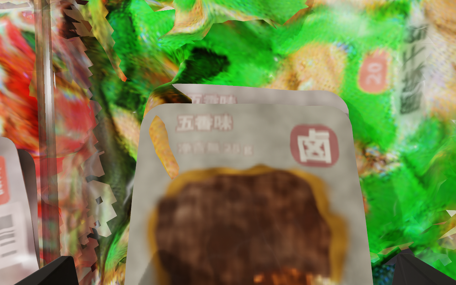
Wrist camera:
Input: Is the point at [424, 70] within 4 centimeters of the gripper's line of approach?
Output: Nope
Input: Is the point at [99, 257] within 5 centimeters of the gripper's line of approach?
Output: Nope
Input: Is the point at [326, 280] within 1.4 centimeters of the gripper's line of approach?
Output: Nope
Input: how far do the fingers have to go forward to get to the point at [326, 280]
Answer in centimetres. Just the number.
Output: 1.5
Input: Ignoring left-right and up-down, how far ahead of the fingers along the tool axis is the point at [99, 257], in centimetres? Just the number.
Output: 7.2
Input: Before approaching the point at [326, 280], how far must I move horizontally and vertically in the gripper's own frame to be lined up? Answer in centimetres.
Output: right: 2.7, down: 1.5
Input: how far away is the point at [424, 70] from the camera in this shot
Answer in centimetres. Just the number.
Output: 17.7
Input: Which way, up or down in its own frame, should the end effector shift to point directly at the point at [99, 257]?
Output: down
